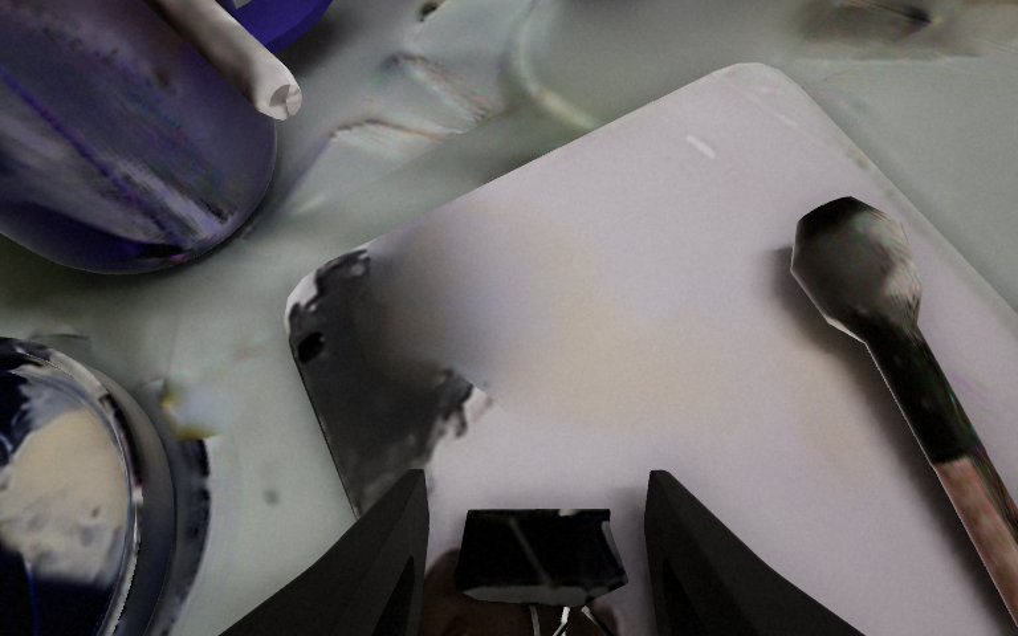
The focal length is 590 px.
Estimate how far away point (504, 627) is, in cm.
10.9
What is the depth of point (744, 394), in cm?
12.5
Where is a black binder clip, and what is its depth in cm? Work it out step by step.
Location: (520, 539)
Endpoints: (454, 572), (625, 572)
Size in pixels = 625 - 454 = 171 px
True size ~ 2.8 cm
Depth = focal length * true size / size in pixels = 590 * 2.8 / 171 = 9.7 cm
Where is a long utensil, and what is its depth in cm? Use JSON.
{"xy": [874, 281], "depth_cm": 11.1}
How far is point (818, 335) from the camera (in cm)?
12.9
